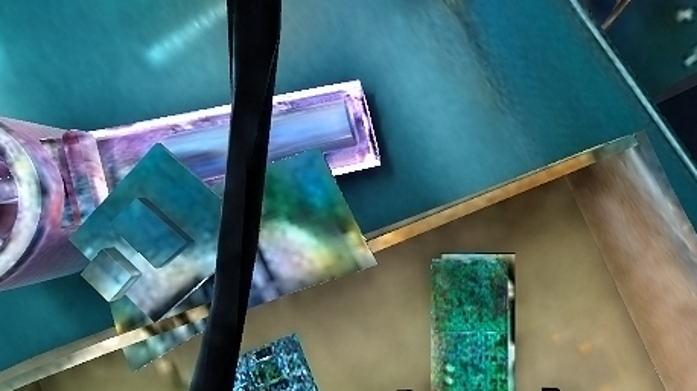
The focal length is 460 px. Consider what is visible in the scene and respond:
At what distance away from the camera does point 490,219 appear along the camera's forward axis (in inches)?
7.03

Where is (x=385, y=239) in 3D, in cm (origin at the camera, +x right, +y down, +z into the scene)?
(1.2, 1.1, 11.6)

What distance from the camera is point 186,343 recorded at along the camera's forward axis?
8.80 inches

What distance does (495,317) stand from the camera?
0.176m

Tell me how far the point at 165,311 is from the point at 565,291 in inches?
5.28

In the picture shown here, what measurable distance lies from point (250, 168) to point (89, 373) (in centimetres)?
20.0

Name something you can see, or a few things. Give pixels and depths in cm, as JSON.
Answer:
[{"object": "circuit board strip", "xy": [474, 289], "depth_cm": 17.8}]

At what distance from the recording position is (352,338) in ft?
0.656

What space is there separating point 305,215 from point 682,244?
0.095 meters

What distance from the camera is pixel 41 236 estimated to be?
18.6 centimetres

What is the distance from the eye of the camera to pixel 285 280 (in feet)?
0.403

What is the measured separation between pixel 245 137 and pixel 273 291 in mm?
62

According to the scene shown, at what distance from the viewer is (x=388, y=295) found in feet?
0.637

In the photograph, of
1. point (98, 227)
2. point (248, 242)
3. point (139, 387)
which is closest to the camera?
point (248, 242)

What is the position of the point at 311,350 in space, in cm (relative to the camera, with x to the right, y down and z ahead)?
(-0.8, 6.3, 20.6)

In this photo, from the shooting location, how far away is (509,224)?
17.6 cm

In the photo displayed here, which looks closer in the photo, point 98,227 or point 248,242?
point 248,242
